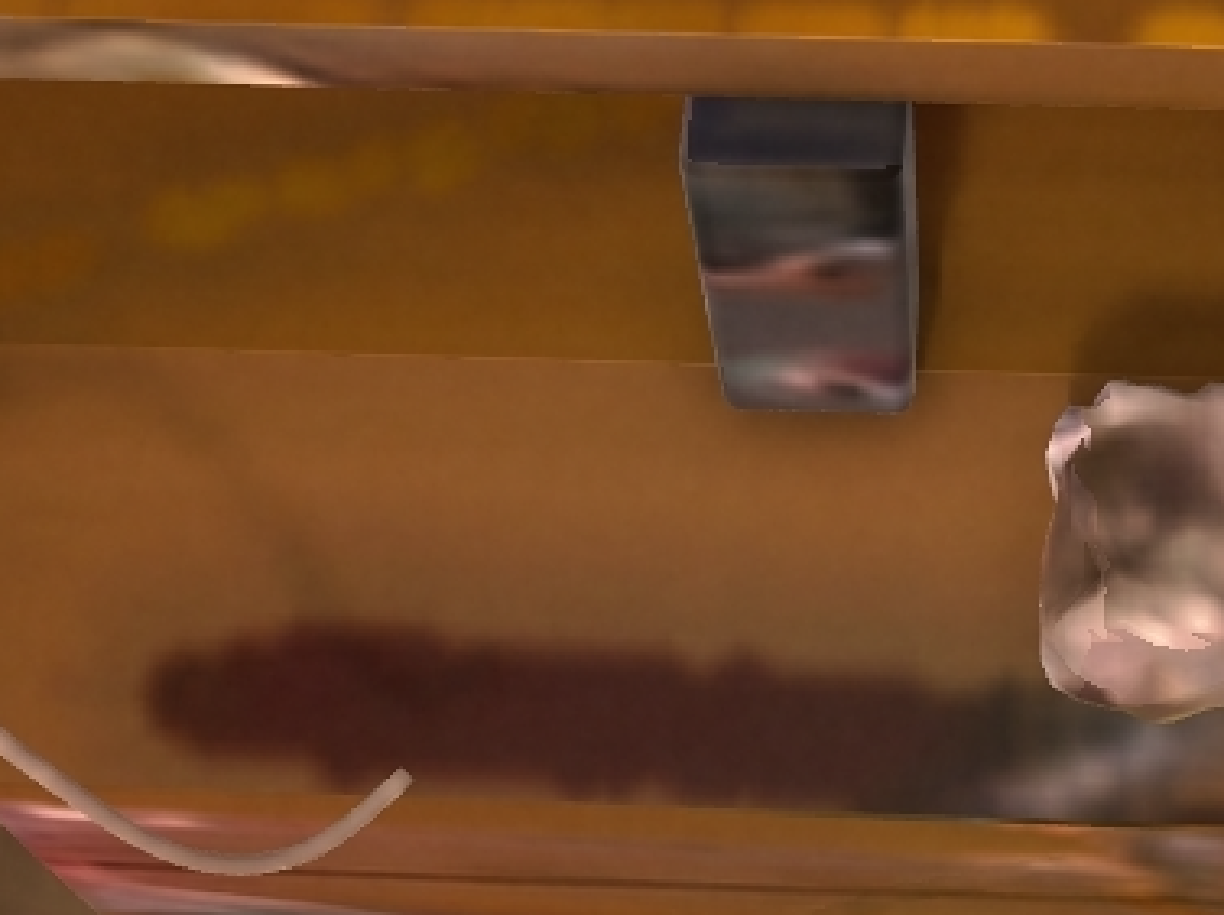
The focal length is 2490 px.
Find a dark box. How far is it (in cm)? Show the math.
Pixel: (832, 332)
Endpoints: (698, 256), (918, 256)
Size in the image = 918 − 698 = 220 px
Physical size ≈ 4.4 cm
Depth = focal length × physical size / size in the image = 2490 × 4.4 / 220 = 49.8 cm
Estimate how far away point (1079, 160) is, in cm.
55.0
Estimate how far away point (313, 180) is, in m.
0.551
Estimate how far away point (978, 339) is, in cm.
53.0
